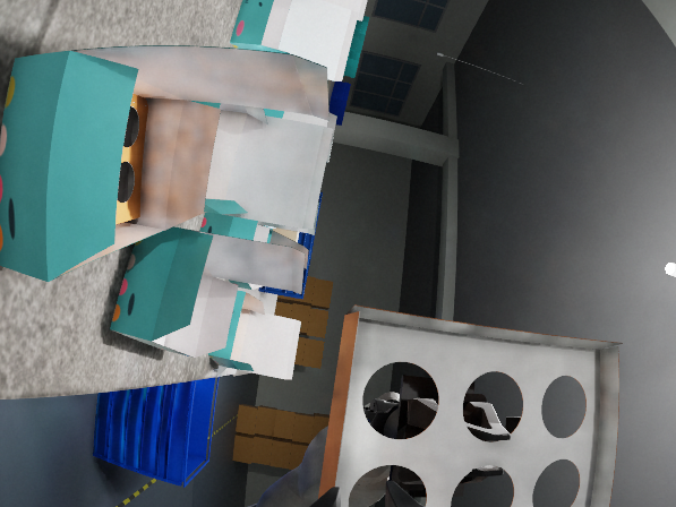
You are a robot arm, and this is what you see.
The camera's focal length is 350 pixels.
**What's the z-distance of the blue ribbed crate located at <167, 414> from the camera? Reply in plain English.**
The camera is separated from the blue ribbed crate located at <167, 414> by 48.1 inches.

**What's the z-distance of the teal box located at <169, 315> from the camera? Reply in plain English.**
The camera is separated from the teal box located at <169, 315> by 14.6 inches.

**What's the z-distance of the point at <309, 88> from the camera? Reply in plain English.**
The camera is separated from the point at <309, 88> by 8.6 inches.

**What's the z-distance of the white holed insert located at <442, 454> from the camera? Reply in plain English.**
The camera is separated from the white holed insert located at <442, 454> by 6.4 inches.

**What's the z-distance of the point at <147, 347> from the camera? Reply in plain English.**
The camera is separated from the point at <147, 347> by 18.7 inches.

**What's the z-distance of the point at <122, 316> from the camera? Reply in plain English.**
The camera is separated from the point at <122, 316> by 14.4 inches.

